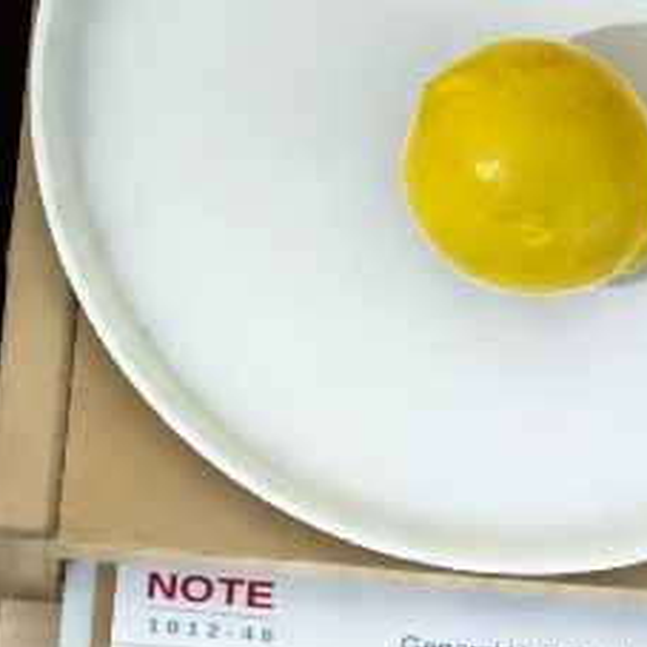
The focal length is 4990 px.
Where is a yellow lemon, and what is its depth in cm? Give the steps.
Position in the image: (571, 143)
Endpoints: (531, 37), (531, 295)
Apparent size = 295 - 37 = 258 px
Actual size ≈ 6.8 cm
Depth = focal length * actual size / apparent size = 4990 * 6.8 / 258 = 131.5 cm
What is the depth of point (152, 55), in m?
1.358
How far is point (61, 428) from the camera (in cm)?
133.8
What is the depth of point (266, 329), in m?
1.344
